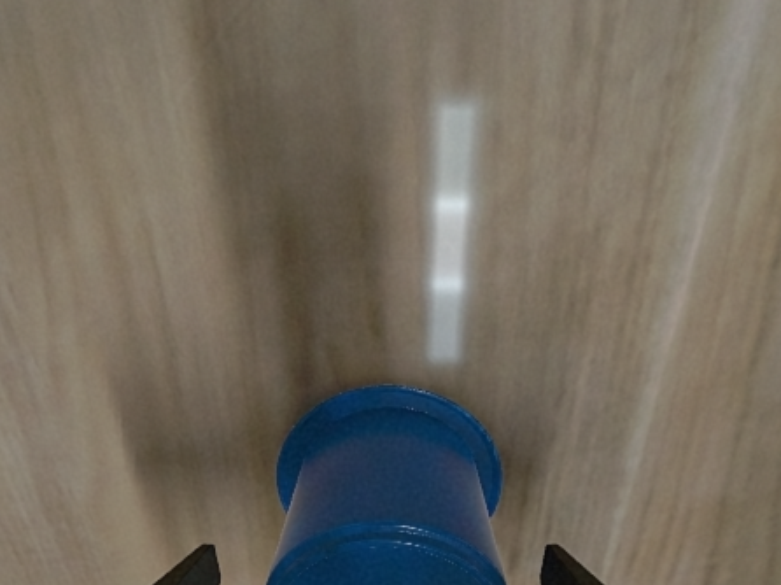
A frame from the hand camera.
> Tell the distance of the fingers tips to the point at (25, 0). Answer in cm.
~16.4 cm.
